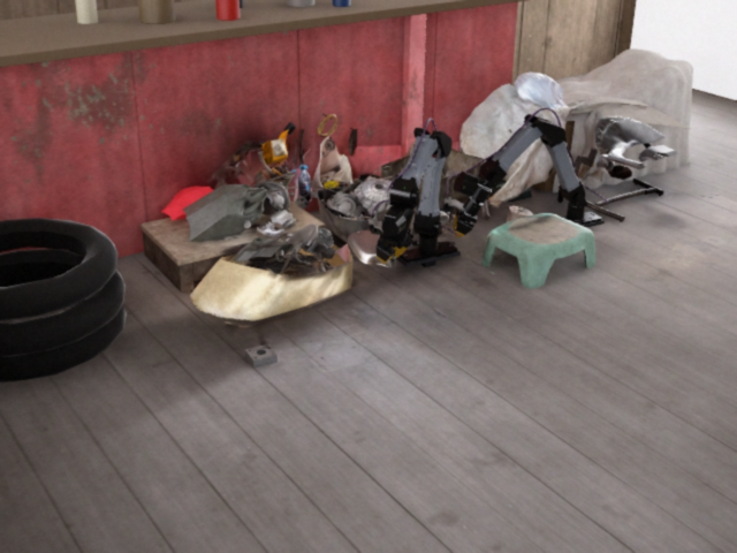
closest to lens, the white cut open jug at (343, 169) or the dark grey engine component at (321, 242)	The dark grey engine component
depth to the green plastic stool at (548, 244)	3.1 m
greater camera distance (the grey crankcase at (270, 249), the white plastic bag at (541, 88))	The white plastic bag
